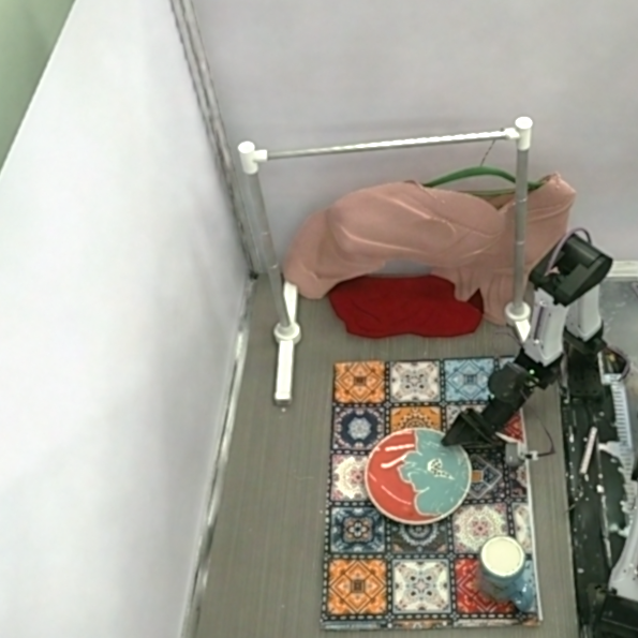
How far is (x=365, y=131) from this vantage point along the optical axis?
181.7 centimetres

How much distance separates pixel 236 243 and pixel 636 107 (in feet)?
3.075

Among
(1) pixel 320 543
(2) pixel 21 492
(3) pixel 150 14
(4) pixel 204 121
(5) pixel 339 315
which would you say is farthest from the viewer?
(5) pixel 339 315

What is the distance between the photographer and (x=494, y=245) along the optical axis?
1820 millimetres

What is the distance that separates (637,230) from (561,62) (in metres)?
0.508

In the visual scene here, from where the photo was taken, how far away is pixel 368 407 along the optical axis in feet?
6.087

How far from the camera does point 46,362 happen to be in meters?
1.103

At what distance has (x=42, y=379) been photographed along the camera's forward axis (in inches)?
42.95

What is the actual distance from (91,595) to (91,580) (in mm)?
21

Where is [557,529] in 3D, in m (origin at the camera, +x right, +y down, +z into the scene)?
(0.462, 0.408, 1.632)

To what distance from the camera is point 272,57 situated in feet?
5.574

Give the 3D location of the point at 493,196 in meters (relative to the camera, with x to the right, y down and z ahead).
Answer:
(0.367, -0.256, 1.804)

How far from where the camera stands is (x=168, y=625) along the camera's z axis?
1550mm

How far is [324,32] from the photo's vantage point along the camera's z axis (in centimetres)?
164.5

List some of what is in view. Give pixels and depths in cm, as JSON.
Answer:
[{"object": "pink garment", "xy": [328, 243], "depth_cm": 195.5}, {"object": "blue mug", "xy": [499, 572], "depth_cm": 147.3}, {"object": "red cloth", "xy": [429, 309], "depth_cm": 197.0}]

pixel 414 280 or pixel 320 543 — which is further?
pixel 414 280

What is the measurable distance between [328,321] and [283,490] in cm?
44.2

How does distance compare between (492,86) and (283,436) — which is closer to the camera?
(492,86)
